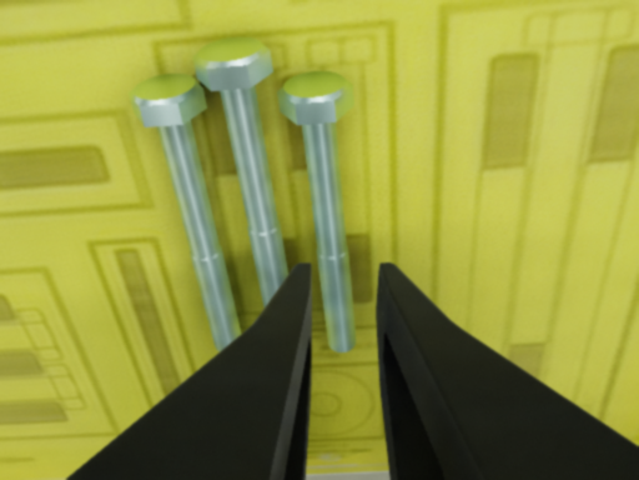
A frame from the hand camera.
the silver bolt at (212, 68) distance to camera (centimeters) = 11
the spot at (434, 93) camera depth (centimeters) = 13
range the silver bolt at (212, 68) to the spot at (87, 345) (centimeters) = 10
